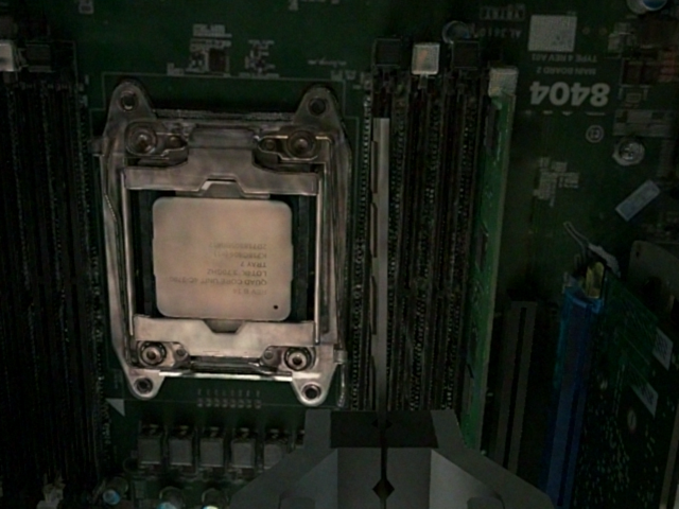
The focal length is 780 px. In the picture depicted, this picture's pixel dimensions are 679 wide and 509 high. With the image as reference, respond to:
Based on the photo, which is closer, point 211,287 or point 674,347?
point 674,347

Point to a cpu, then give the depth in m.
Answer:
(214, 238), 0.237 m

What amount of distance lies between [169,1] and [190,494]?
6.49 inches

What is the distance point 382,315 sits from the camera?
149 millimetres

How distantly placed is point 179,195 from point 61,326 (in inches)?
2.44

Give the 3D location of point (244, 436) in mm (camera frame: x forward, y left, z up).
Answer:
(262, 32, -61)

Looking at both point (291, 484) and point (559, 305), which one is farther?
point (559, 305)

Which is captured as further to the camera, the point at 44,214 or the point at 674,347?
the point at 44,214

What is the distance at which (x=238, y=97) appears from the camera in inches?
9.11

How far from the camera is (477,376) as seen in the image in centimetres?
22.7

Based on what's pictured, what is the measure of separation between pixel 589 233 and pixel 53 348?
17.4 centimetres

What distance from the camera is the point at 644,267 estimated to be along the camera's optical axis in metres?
0.213

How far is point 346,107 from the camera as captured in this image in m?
0.232

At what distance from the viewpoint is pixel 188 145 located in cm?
23.3

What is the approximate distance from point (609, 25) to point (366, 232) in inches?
3.61

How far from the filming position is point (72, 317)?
0.247 meters

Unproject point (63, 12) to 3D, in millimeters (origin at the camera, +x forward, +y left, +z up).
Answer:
(225, 80, 70)

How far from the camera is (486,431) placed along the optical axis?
0.264 metres
